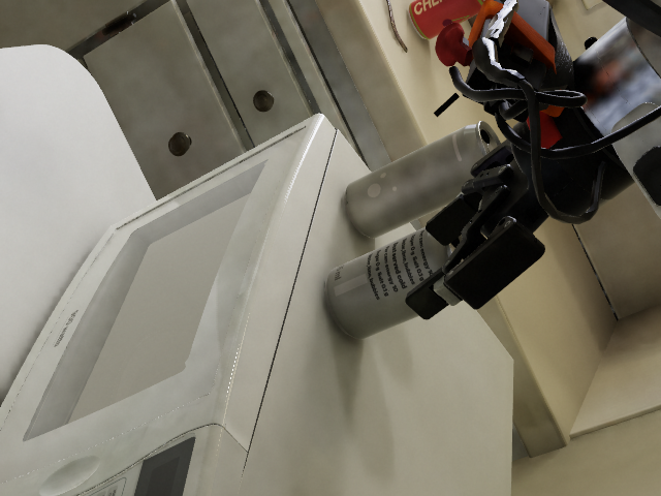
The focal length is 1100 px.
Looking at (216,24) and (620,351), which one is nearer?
(216,24)

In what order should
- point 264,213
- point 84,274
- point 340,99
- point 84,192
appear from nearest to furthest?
1. point 264,213
2. point 84,274
3. point 84,192
4. point 340,99

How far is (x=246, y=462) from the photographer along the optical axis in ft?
2.441

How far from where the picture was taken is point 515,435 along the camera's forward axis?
1620mm

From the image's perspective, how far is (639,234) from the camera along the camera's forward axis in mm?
2020

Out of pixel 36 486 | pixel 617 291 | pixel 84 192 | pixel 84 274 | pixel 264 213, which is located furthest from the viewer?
pixel 617 291

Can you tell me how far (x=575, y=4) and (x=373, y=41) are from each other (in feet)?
1.888

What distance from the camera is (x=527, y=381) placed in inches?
62.28

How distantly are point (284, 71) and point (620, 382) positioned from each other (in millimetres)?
707

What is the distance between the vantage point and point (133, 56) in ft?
5.700

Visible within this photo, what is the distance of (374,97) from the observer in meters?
1.588

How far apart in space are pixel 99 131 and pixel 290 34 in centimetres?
43.9

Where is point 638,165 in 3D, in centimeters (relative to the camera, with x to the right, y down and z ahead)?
(17.3, -4.6, 61.5)

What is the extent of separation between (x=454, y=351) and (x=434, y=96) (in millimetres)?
670

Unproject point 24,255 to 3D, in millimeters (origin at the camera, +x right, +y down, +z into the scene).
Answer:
(-306, 8, 1095)

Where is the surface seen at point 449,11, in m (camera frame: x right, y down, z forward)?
(0.185, -0.365, 1.694)

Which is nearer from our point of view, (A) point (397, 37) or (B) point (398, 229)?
(B) point (398, 229)

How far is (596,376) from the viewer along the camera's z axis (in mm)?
1796

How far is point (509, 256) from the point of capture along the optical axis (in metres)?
0.649

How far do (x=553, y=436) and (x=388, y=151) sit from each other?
476 millimetres

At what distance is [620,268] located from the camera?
204.8 centimetres

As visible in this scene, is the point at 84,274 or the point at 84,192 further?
the point at 84,192

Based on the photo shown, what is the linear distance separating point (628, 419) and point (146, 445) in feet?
3.167
